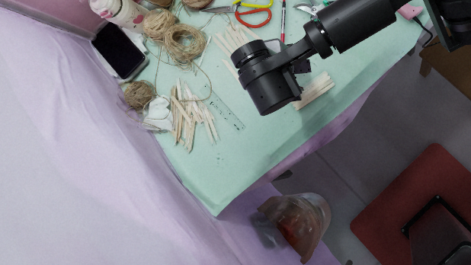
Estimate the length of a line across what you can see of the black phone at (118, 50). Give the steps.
Actual size ≈ 9.1 cm
Edges: (107, 61), (131, 39)
Apparent size = sqrt((131 - 107)^2 + (61 - 39)^2) = 33 px
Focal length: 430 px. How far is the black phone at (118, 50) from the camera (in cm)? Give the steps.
Depth = focal length * actual size / apparent size = 430 * 9.1 / 33 = 118.6 cm
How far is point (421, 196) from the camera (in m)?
1.593
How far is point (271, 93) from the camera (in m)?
0.618
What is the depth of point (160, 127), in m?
1.110
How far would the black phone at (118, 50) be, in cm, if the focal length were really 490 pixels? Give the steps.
Depth = focal length * actual size / apparent size = 490 * 9.1 / 33 = 135.1 cm
